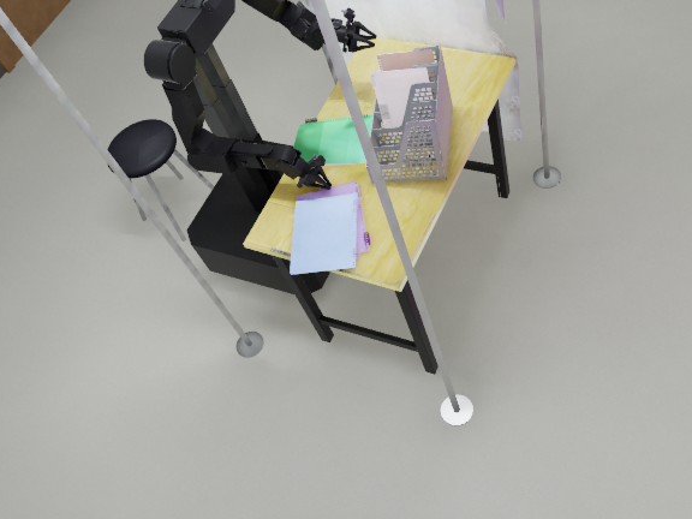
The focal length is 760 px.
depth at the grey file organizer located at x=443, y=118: 2.42 m
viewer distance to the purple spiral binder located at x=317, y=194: 2.56 m
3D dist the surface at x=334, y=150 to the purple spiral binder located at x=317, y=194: 0.19 m
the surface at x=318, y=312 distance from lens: 2.95 m
